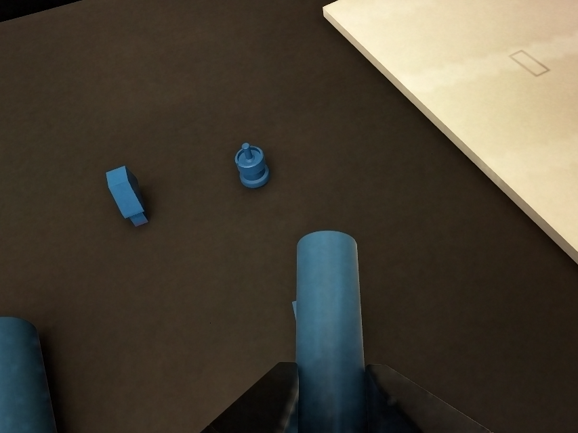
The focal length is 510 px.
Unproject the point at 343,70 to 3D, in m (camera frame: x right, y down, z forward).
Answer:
(0.031, -0.082, 0.289)

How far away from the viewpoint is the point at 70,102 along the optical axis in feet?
1.022

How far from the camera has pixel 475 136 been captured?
238 millimetres

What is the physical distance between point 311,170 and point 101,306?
4.52 inches

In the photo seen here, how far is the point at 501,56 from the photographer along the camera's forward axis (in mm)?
266

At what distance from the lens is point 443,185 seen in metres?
0.233

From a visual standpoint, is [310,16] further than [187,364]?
Yes

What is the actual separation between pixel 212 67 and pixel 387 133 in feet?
0.393

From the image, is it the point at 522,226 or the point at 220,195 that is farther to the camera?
the point at 220,195

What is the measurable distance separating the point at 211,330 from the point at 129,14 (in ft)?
0.838

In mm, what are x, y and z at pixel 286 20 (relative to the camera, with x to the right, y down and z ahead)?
(-1, -125, 326)

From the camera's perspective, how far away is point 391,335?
19.5 centimetres

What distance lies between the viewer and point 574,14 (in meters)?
0.276

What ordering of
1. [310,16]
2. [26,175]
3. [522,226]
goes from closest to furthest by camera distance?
[522,226] → [26,175] → [310,16]

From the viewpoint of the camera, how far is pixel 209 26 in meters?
0.336

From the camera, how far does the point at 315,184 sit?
245 mm

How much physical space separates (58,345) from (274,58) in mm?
195
